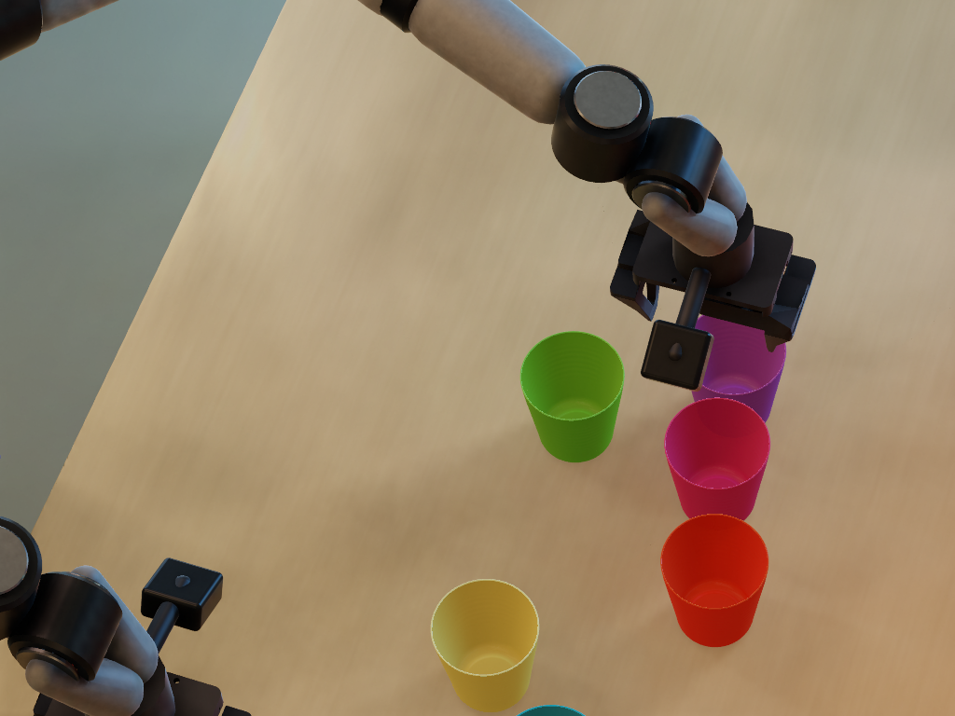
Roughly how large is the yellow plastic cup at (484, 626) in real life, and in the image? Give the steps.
Physical size ≈ 9.9 cm
Endpoints: (484, 579), (484, 712)
Apparent size = 712 − 579 = 133 px
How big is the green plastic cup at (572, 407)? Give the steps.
Physical size ≈ 10.0 cm
Endpoints: (572, 331), (572, 462)
Apparent size = 462 − 331 = 131 px
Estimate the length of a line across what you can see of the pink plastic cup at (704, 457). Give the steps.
Physical size ≈ 7.4 cm
Endpoints: (666, 456), (767, 460)
Apparent size = √((767 − 666)² + (460 − 456)²) = 101 px
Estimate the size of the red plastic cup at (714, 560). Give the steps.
Physical size ≈ 9.8 cm
Endpoints: (699, 515), (740, 638)
Apparent size = √((740 − 699)² + (638 − 515)²) = 130 px
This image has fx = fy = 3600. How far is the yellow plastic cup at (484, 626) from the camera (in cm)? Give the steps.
Depth = focal length × physical size ÷ apparent size = 3600 × 9.9 ÷ 133 = 268.0 cm
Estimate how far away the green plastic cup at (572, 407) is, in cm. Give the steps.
Depth = focal length × physical size ÷ apparent size = 3600 × 10.0 ÷ 131 = 274.8 cm
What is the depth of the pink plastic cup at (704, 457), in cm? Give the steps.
Depth = focal length × physical size ÷ apparent size = 3600 × 7.4 ÷ 101 = 263.8 cm
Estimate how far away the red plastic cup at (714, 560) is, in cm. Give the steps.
Depth = focal length × physical size ÷ apparent size = 3600 × 9.8 ÷ 130 = 271.4 cm
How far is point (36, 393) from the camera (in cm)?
364.0
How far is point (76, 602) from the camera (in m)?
2.193
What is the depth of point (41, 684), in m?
2.190
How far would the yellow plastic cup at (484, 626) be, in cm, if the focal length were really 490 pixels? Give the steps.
Depth = focal length × physical size ÷ apparent size = 490 × 9.9 ÷ 133 = 36.5 cm
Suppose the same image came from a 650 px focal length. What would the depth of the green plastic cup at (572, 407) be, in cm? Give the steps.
Depth = focal length × physical size ÷ apparent size = 650 × 10.0 ÷ 131 = 49.6 cm
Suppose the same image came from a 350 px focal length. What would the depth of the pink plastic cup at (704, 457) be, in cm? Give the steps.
Depth = focal length × physical size ÷ apparent size = 350 × 7.4 ÷ 101 = 25.6 cm
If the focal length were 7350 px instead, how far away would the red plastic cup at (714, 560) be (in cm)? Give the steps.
Depth = focal length × physical size ÷ apparent size = 7350 × 9.8 ÷ 130 = 554.1 cm
